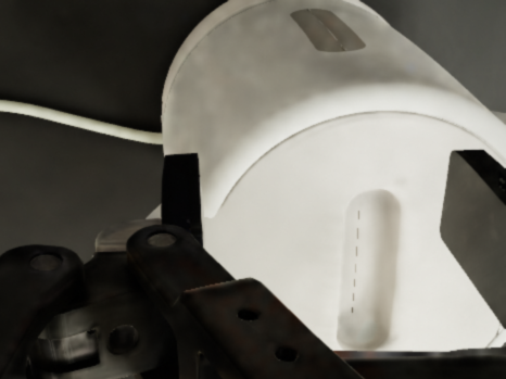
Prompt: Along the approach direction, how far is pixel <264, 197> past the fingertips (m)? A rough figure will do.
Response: ~0.06 m

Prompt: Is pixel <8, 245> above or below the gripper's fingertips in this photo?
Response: below

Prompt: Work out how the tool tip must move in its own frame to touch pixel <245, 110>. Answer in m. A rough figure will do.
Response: left 0.01 m, down 0.01 m and forward 0.08 m

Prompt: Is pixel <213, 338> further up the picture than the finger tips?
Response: no

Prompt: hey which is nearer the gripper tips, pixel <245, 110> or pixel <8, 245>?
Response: pixel <245, 110>

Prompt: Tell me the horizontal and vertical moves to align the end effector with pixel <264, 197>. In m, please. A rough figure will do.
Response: left 0.00 m and down 0.03 m

